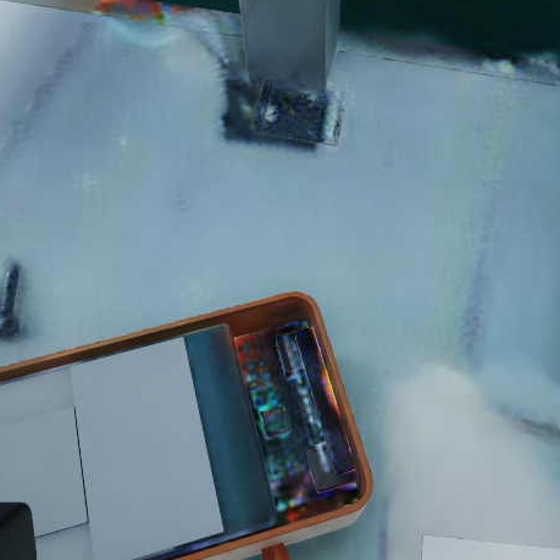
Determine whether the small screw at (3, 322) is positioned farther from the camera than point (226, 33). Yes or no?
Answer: No.
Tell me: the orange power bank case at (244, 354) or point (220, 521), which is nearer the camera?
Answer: point (220, 521)
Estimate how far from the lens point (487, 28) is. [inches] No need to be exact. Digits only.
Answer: 12
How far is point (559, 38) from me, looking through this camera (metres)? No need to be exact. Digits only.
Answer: 0.30
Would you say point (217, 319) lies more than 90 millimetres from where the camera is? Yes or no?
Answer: Yes.
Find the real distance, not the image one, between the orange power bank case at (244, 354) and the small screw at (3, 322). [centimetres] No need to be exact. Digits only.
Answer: 10
